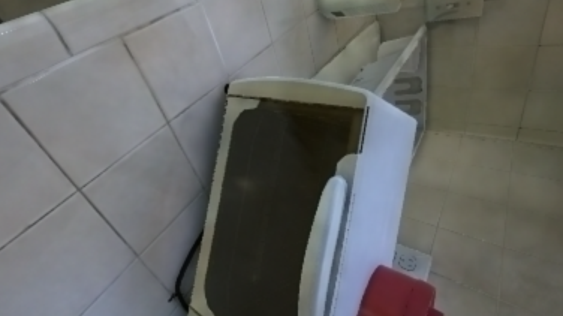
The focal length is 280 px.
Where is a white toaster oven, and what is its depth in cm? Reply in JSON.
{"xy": [297, 228], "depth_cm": 28.5}
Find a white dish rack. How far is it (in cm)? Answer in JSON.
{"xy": [402, 63], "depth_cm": 58.5}
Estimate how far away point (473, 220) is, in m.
0.619
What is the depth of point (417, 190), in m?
0.722
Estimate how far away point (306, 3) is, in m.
0.518
